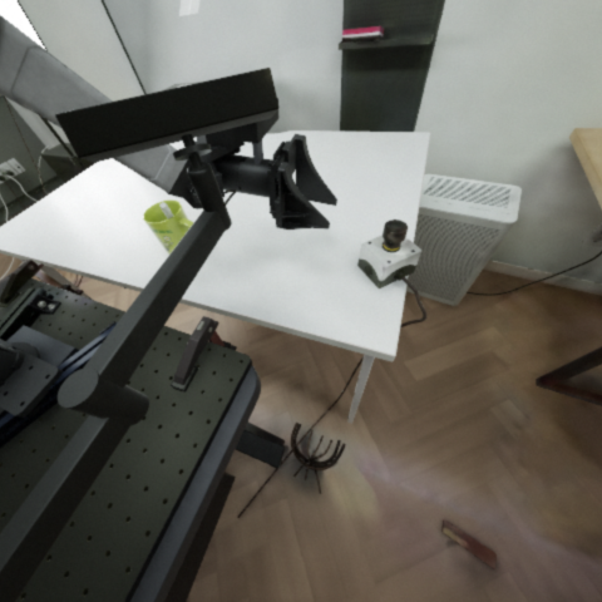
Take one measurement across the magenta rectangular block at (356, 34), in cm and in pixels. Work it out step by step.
Physical span ≈ 13.7 cm
Edges: (342, 35), (383, 33)
Span in pixels = √((383 − 342)² + (35 − 33)²) = 41 px
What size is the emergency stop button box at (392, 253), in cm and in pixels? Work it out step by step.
Physical span ≈ 9.7 cm
Edges: (367, 275), (409, 239)
Span in pixels = √((409 − 367)² + (275 − 239)²) = 55 px
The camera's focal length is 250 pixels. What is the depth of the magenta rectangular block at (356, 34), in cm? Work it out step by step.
Depth = focal length × physical span ÷ span in pixels = 250 × 13.7 ÷ 41 = 83.5 cm
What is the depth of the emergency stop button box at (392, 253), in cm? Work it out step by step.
Depth = focal length × physical span ÷ span in pixels = 250 × 9.7 ÷ 55 = 44.1 cm
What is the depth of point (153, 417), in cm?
35.1
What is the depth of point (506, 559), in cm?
74.0
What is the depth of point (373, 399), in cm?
104.3
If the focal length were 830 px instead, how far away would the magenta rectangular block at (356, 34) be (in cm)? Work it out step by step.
Depth = focal length × physical span ÷ span in pixels = 830 × 13.7 ÷ 41 = 277.3 cm
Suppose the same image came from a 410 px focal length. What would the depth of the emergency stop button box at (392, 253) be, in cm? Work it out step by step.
Depth = focal length × physical span ÷ span in pixels = 410 × 9.7 ÷ 55 = 72.3 cm
